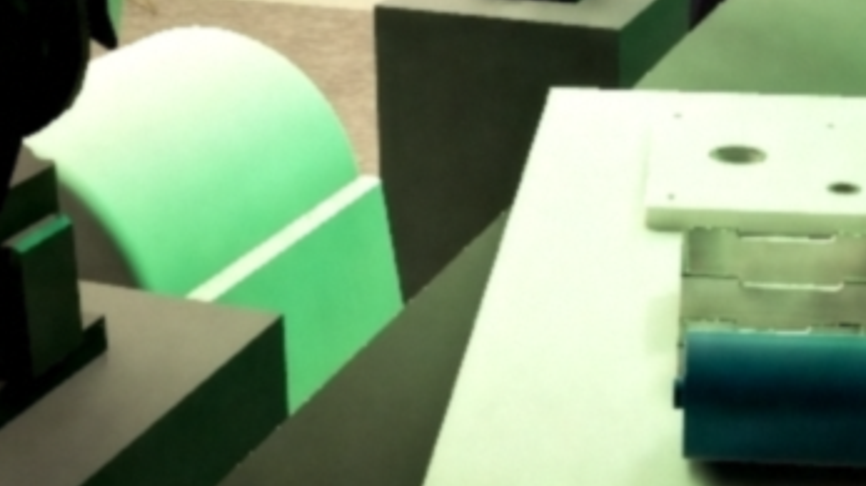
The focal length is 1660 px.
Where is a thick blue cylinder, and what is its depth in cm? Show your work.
Position in the image: (754, 409)
Edge pixels: (792, 462), (797, 334)
Size in pixels = sqrt((797 - 792)^2 + (462 - 334)^2) = 128 px
Physical size: about 3.2 cm
Distance = focal length * physical size / size in pixels = 1660 * 3.2 / 128 = 41.5 cm
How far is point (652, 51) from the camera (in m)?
0.920
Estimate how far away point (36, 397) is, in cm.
47.5
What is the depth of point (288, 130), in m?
0.764
